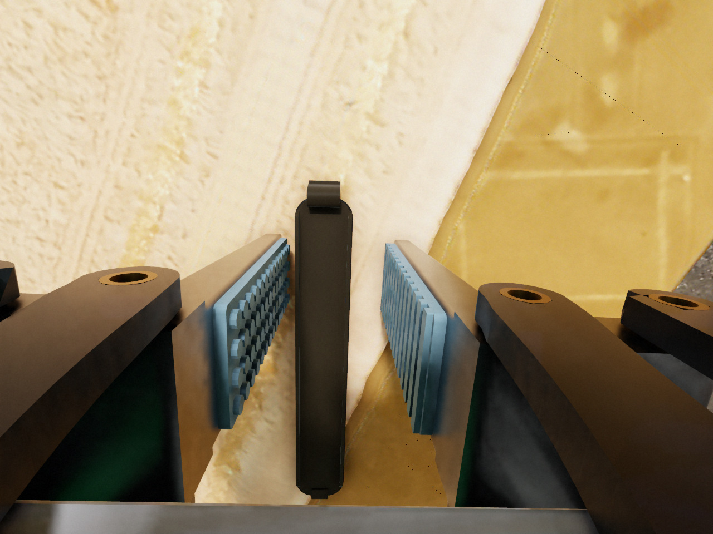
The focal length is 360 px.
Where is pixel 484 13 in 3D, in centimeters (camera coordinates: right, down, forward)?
(3.6, -7.1, 10.1)

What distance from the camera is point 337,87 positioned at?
10.4 cm

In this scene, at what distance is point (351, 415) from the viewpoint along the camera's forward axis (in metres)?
0.136

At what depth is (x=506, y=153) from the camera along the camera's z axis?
11.4 cm

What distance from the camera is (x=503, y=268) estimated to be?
0.124 meters

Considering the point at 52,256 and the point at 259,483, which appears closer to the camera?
the point at 52,256

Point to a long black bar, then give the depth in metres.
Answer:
(318,352), 0.122 metres

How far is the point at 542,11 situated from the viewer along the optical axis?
0.105m

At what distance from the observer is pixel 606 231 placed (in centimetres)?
12.2

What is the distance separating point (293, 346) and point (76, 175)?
0.275 feet

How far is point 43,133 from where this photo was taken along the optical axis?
10.4 cm

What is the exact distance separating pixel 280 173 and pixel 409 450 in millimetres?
113

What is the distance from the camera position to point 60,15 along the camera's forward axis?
9.7cm

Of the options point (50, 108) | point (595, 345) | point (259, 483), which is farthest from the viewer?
point (259, 483)

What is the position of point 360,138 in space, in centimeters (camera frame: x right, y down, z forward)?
(0.1, -3.8, 10.8)

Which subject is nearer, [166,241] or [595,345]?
[595,345]

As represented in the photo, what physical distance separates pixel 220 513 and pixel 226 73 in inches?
4.37
